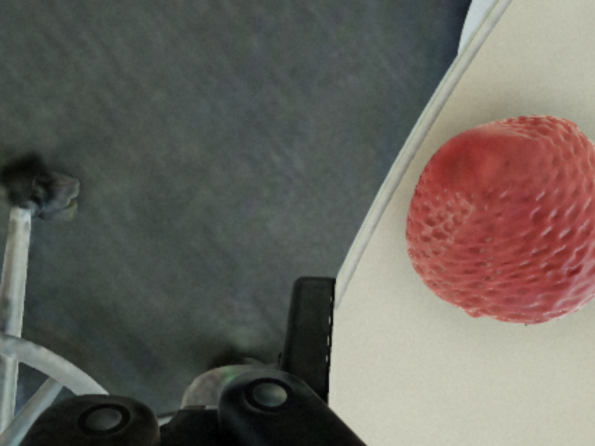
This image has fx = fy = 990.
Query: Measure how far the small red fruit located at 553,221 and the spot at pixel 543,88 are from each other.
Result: 51 millimetres.
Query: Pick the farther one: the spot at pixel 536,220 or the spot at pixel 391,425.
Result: The spot at pixel 391,425.
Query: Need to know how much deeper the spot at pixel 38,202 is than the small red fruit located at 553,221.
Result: 1117 millimetres.
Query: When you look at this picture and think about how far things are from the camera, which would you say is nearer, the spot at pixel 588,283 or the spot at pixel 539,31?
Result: The spot at pixel 588,283.
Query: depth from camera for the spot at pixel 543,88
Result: 227 millimetres.
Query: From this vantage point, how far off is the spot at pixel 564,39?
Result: 223 millimetres.
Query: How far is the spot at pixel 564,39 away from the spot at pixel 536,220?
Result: 56 millimetres.
